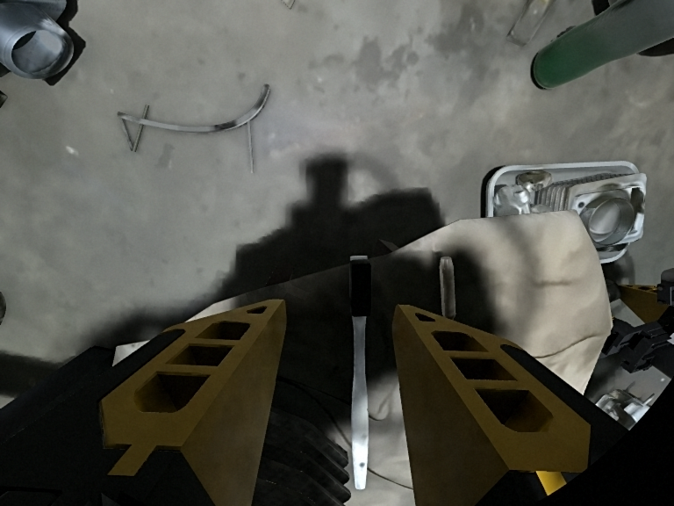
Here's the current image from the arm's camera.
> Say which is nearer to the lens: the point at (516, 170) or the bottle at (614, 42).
the bottle at (614, 42)
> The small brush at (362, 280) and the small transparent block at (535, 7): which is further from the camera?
the small transparent block
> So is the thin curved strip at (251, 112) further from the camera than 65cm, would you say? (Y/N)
N
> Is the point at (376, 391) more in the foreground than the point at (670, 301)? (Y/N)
Y
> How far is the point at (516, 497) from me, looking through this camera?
about 3.5cm
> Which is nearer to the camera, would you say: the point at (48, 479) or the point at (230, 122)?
the point at (48, 479)
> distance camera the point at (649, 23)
about 27.7cm
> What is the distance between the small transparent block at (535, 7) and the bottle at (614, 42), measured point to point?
about 15.3cm
